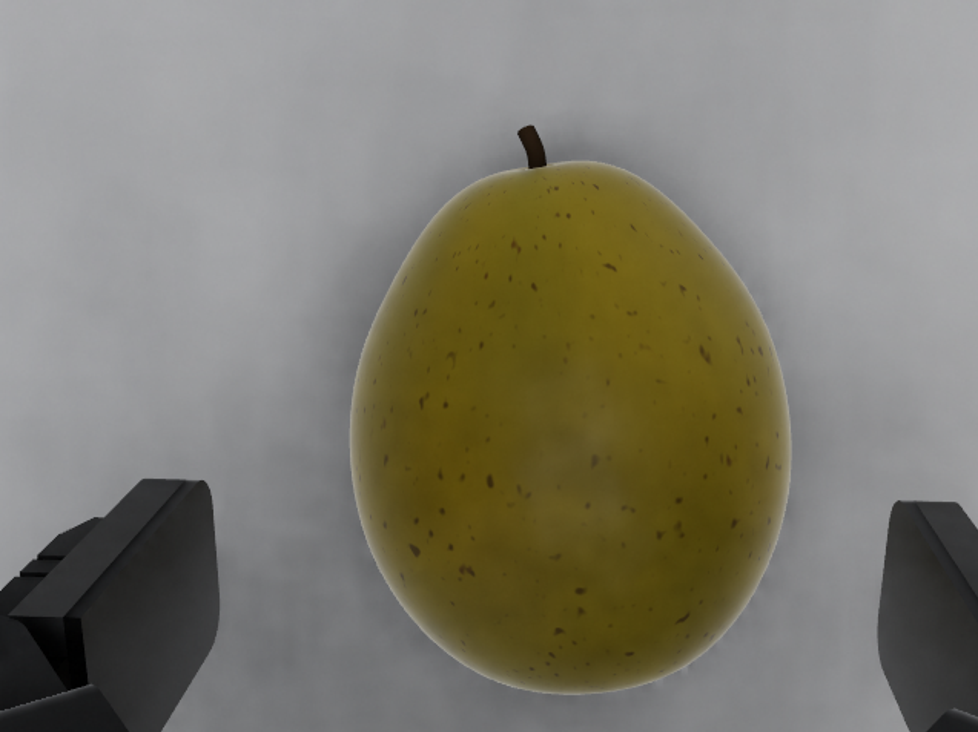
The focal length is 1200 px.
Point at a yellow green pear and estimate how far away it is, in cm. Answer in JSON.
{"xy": [631, 533], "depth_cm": 13.4}
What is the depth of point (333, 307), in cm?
18.6
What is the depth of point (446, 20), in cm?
17.2
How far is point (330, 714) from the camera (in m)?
0.208
